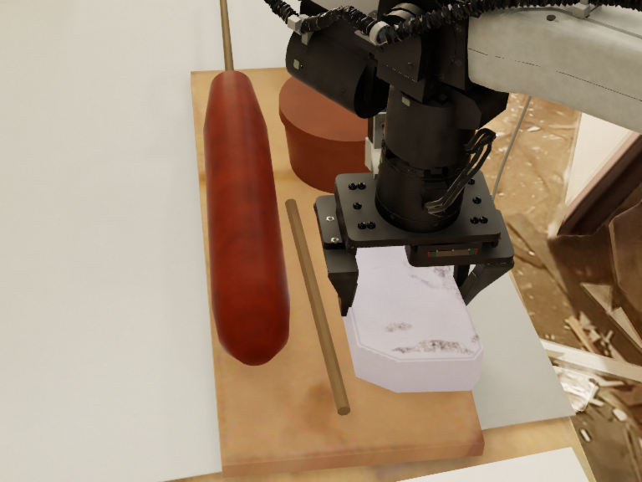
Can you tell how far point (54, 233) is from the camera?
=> Close to 1.063 m.
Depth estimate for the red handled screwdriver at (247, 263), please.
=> It's roughly 0.943 m from the lens.
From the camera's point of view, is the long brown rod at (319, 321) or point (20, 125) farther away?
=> My answer is point (20, 125).
